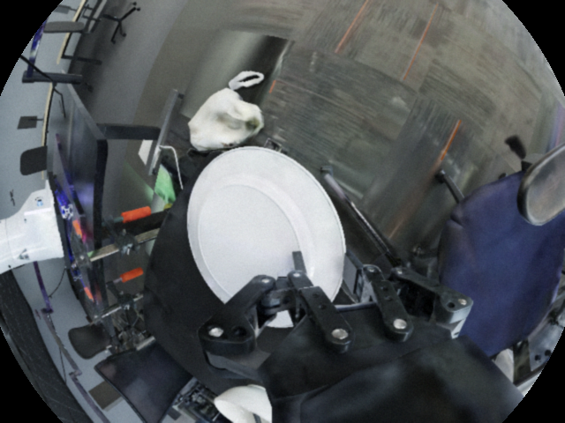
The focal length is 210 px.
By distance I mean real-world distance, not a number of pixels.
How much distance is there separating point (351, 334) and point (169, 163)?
4.801 feet

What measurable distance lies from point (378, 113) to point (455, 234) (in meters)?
0.60

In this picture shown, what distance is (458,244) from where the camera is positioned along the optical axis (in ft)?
1.09

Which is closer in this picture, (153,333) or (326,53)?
(153,333)

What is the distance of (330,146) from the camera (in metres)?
0.84

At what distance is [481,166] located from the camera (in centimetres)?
58.8

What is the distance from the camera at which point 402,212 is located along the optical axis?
77.4 centimetres

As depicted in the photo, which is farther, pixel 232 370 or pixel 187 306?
pixel 187 306

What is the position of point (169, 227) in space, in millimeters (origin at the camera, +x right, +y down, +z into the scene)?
(-159, 23, 265)

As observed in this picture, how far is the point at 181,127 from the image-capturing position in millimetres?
1149

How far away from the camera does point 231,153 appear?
0.627 feet

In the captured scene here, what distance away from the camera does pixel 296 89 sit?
0.84m

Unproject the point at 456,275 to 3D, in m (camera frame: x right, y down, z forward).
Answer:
(0.390, 0.143, 0.341)

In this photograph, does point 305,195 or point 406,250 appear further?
point 406,250

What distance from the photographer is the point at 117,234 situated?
31.3cm

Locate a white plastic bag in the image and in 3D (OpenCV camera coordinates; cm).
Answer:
(225, 123), at (-27.5, -42.4, 93.1)

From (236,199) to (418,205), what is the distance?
0.82 m

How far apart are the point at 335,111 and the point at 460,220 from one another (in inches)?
26.18
